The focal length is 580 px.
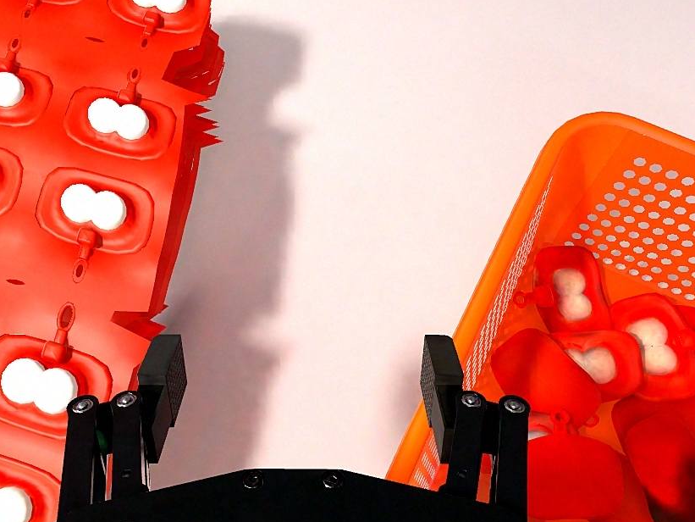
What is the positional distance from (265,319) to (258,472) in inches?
7.72

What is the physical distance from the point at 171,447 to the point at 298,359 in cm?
7.7

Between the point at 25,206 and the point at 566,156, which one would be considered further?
the point at 566,156

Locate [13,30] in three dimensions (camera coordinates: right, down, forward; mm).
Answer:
(-157, -108, 264)

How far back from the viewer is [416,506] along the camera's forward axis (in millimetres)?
115

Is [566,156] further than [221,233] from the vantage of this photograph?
No

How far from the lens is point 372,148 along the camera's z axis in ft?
1.14

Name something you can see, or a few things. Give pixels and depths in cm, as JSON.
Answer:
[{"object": "orange basket", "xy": [603, 134], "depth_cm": 26.2}]

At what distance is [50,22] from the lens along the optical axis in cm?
26.7

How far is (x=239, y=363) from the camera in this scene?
30.8 cm

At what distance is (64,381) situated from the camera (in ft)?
0.69

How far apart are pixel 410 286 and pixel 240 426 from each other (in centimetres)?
11.6

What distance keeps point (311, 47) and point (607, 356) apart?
249 mm

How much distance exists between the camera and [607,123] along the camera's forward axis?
25.7cm

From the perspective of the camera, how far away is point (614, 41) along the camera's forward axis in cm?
37.6

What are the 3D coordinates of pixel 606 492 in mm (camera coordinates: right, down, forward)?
(118, 106, 276)

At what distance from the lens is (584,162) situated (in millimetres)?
278
